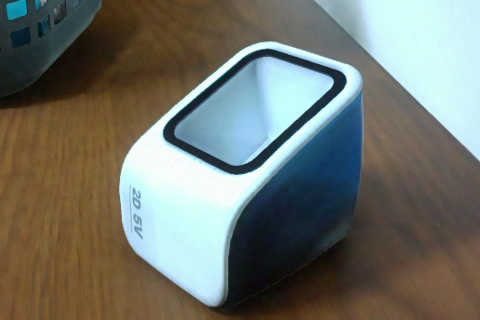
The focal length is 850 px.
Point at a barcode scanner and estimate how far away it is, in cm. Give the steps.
Location: (293, 140)
Opposite edges: (149, 263), (361, 86)
Span in the image = √((361 − 149)² + (263 − 86)²) = 276 px
Physical span ≈ 13.8 cm
Depth = focal length × physical span ÷ span in the image = 850 × 13.8 ÷ 276 = 42.5 cm
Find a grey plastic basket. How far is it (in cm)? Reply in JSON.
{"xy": [41, 53], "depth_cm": 66.2}
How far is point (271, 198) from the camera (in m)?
0.391
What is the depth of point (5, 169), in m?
0.565
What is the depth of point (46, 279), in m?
0.443
